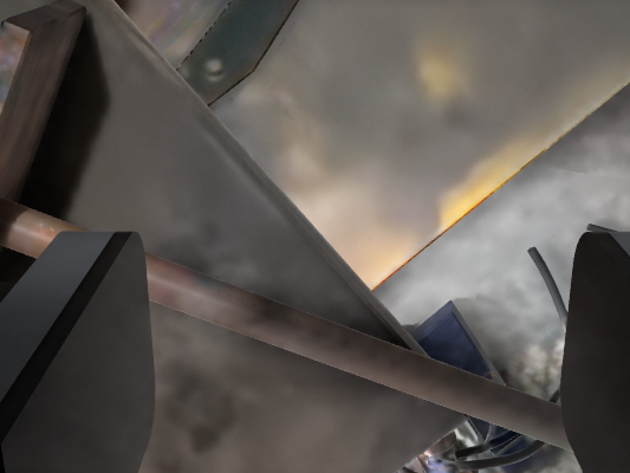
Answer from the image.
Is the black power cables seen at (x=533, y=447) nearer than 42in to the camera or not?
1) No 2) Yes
2) Yes
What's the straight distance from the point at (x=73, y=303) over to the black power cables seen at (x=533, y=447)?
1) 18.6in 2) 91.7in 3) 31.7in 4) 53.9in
3) 31.7in
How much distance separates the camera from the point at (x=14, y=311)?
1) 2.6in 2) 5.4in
1) 2.6in
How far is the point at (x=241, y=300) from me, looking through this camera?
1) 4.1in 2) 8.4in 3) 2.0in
2) 8.4in
